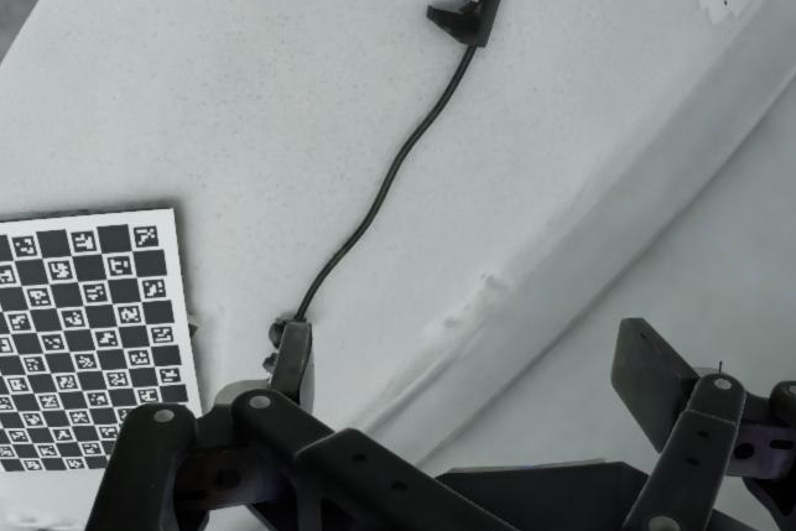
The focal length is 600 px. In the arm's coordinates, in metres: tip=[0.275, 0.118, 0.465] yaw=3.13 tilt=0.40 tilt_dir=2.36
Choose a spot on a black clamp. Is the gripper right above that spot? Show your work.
Black clamp: at (473, 31)
Spot straight below the gripper: (259, 28)
Offset right in the picture ≈ 0.191 m
Offset up in the picture ≈ -0.009 m
Picture right, in the arm's axes = (cos(yaw), sin(yaw)) = (cos(3.13), sin(3.13)) = (-1.000, 0.012)
Picture up, in the arm's axes = (-sin(yaw), cos(yaw)) = (-0.012, -1.000)
Move = offset right × picture right + offset up × picture up = 0.191 × (-1.000, 0.012) + (-0.009) × (-0.012, -1.000) = (-0.191, 0.011) m
Target = tip + move = (0.275, 0.118) + (-0.191, 0.011) = (0.084, 0.129) m
Length of the move = √((-0.191)² + 0.011²) = 0.191 m
Lined up (within 0.02 m)? 0.191 ≥ 0.02, so no
